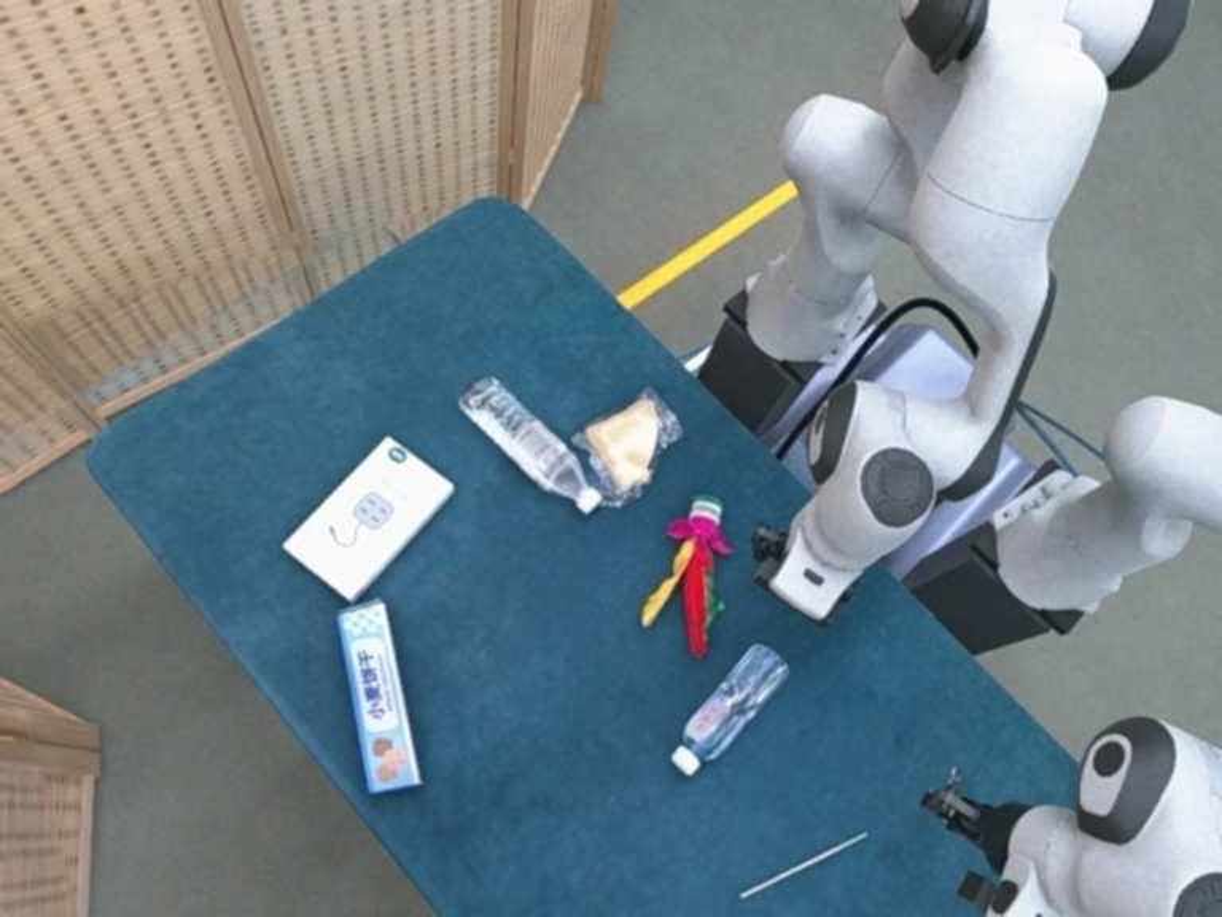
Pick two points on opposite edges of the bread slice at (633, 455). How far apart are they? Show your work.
True size ~ 11.2 cm
Opposite edges: (607, 413), (650, 481)
Size in the image = sqrt((650 - 607)**2 + (481 - 413)**2) = 80 px
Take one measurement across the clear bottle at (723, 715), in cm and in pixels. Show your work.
True size ~ 16.2 cm
Opposite edges: (691, 752), (777, 653)
Size in the image = sqrt((777 - 691)**2 + (752 - 653)**2) = 131 px
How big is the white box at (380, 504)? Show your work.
True size ~ 19.1 cm
Opposite edges: (318, 574), (420, 461)
Size in the image = sqrt((420 - 318)**2 + (574 - 461)**2) = 152 px
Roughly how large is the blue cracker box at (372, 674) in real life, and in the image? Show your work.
True size ~ 21.5 cm
Opposite edges: (357, 605), (397, 789)
Size in the image = sqrt((397 - 357)**2 + (789 - 605)**2) = 188 px
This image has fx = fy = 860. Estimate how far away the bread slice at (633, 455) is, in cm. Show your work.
Depth = focal length * true size / size in the image = 860 * 11.2 / 80 = 120.4 cm
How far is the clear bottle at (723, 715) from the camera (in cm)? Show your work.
Depth = focal length * true size / size in the image = 860 * 16.2 / 131 = 106.4 cm
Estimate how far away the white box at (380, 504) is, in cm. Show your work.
Depth = focal length * true size / size in the image = 860 * 19.1 / 152 = 108.1 cm
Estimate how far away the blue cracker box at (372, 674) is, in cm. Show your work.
Depth = focal length * true size / size in the image = 860 * 21.5 / 188 = 98.4 cm
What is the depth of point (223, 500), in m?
1.106
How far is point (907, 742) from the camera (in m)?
1.113
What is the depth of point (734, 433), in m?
1.246
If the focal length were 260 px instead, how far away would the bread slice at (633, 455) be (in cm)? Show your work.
Depth = focal length * true size / size in the image = 260 * 11.2 / 80 = 36.4 cm
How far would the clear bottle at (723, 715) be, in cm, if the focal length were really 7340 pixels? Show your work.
Depth = focal length * true size / size in the image = 7340 * 16.2 / 131 = 907.7 cm
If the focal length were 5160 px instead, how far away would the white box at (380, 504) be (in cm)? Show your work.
Depth = focal length * true size / size in the image = 5160 * 19.1 / 152 = 648.4 cm
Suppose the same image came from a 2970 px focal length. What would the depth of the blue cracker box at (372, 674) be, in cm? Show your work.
Depth = focal length * true size / size in the image = 2970 * 21.5 / 188 = 339.7 cm
